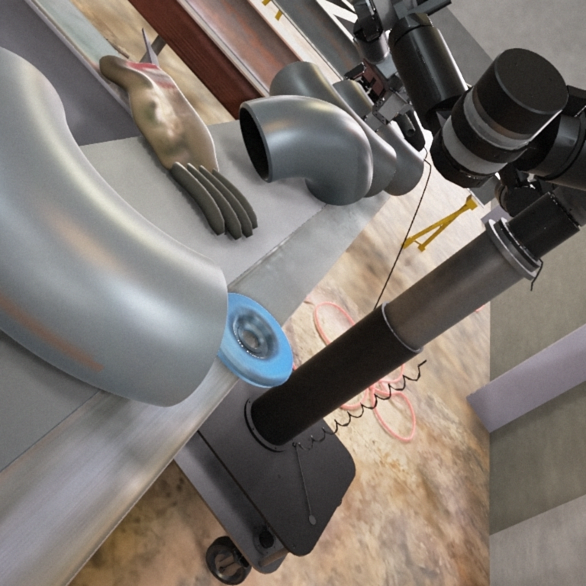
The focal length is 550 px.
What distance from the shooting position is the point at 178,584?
5.466 ft

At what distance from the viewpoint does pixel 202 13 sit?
1.598 m

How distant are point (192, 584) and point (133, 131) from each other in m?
1.491

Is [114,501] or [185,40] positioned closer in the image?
[114,501]

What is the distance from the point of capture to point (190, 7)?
5.223 feet

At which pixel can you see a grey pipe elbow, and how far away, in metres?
[288, 130], 0.708 metres

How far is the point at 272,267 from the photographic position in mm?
679

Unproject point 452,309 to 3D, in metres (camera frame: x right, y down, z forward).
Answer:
(0.395, 0.041, 1.358)

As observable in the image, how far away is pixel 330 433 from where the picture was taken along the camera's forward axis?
5.432 ft

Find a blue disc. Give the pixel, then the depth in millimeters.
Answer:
(274,349), 556 millimeters

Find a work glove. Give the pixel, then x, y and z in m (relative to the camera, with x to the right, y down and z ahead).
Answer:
[172,115], at (-0.144, -0.213, 0.656)

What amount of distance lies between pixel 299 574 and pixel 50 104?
2.035 meters

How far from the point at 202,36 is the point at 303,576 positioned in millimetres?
1869

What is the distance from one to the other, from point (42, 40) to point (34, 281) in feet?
1.799

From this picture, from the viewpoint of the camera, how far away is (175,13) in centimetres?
158.0

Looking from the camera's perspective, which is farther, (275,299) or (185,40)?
(185,40)

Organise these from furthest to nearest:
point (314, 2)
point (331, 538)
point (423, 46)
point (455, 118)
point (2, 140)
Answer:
point (314, 2), point (331, 538), point (423, 46), point (455, 118), point (2, 140)

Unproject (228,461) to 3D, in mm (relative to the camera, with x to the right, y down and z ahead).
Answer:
(-182, 474, 1541)

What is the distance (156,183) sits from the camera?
595 millimetres

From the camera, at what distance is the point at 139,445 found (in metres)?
0.387
